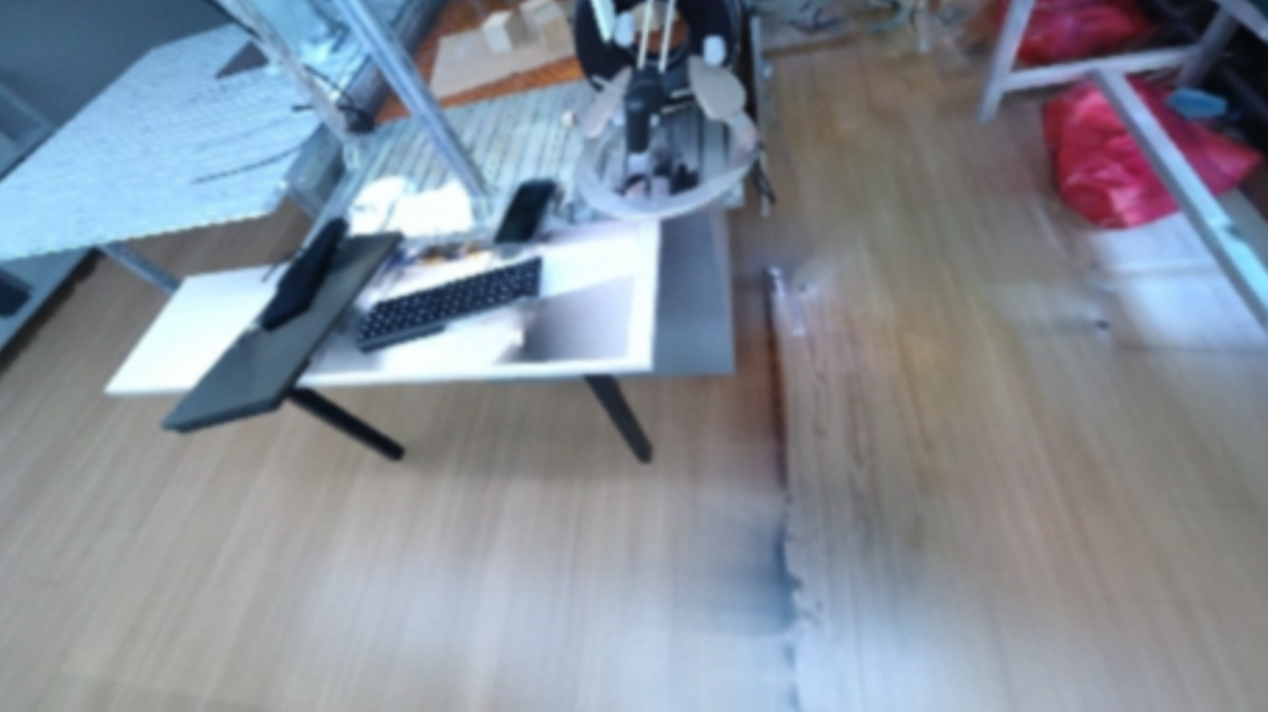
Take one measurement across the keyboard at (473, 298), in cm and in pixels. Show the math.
Actual size ~ 28.0 cm
Edge pixels: (360, 331), (538, 280)
Size in pixels = sqrt((538 - 360)**2 + (331 - 280)**2) = 185 px
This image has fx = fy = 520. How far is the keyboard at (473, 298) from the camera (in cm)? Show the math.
Distance from the camera = focal length * actual size / size in pixels = 520 * 28.0 / 185 = 78.7 cm
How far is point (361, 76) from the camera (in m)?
1.166
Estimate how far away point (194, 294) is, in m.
0.995
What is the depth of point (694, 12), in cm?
71.8
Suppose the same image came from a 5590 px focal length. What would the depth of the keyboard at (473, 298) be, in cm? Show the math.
Distance from the camera = focal length * actual size / size in pixels = 5590 * 28.0 / 185 = 846.1 cm
